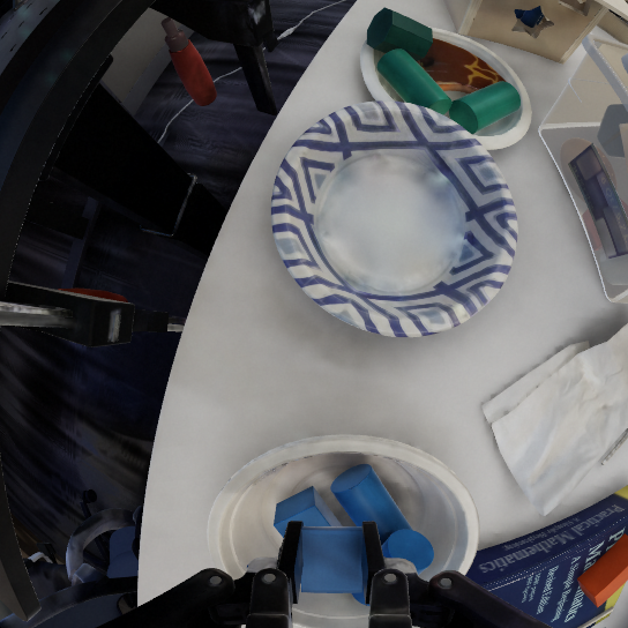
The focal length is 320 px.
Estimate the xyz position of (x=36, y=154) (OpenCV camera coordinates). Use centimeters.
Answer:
(-10.4, -5.8, 7.4)

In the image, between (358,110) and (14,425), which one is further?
(14,425)

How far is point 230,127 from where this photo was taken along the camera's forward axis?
101.2 cm

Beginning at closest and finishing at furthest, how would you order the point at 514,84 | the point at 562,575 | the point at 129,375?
the point at 562,575 → the point at 514,84 → the point at 129,375

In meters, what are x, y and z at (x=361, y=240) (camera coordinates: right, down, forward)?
(0.031, -0.048, 0.200)

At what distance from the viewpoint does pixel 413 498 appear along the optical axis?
180 mm

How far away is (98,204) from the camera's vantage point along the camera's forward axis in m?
0.957

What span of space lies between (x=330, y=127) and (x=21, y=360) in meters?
1.697

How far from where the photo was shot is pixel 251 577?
0.086 meters

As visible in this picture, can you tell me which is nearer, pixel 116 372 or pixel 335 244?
pixel 335 244

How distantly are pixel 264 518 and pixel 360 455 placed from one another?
0.268 ft

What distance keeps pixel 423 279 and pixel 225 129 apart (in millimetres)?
1129

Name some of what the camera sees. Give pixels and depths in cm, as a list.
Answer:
- dark green block (417, 37): 16.7 cm
- white napkin (559, 449): 17.0 cm
- clear plastic box (607, 143): 12.2 cm
- green cylinder (494, 107): 17.0 cm
- patterned plate (445, 226): 19.7 cm
- blue block (331, 547): 11.5 cm

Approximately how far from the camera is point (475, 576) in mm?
153

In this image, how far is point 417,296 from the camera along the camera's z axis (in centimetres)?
18.8

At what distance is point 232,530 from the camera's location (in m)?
0.150

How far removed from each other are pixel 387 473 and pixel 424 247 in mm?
152

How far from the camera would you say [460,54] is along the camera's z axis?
0.187m
